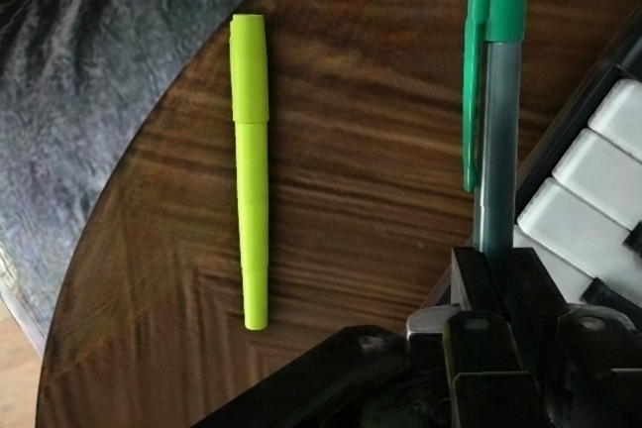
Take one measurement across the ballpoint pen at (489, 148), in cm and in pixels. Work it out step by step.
Physical size ≈ 1.2 cm
Opposite edges: (463, 147), (517, 150)
Size in the image = √((517 − 463)² + (150 − 147)²) = 54 px
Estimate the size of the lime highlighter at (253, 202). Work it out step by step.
Physical size ≈ 7.7 cm
Opposite edges: (251, 123), (257, 329)
Size in the image = √((257 − 251)² + (329 − 123)²) = 206 px
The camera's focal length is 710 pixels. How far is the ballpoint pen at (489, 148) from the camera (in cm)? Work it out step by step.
Distance from the camera = focal length × physical size ÷ size in the image = 710 × 1.2 ÷ 54 = 15.8 cm
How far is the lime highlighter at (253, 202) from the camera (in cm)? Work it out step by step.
Distance from the camera = focal length × physical size ÷ size in the image = 710 × 7.7 ÷ 206 = 26.5 cm
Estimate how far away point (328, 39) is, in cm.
24.8
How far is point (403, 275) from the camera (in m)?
0.27
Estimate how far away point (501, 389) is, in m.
0.10
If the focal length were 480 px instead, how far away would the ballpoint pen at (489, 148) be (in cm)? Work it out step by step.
Distance from the camera = focal length × physical size ÷ size in the image = 480 × 1.2 ÷ 54 = 10.7 cm
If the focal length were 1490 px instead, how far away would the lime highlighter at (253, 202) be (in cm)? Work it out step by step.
Distance from the camera = focal length × physical size ÷ size in the image = 1490 × 7.7 ÷ 206 = 55.7 cm
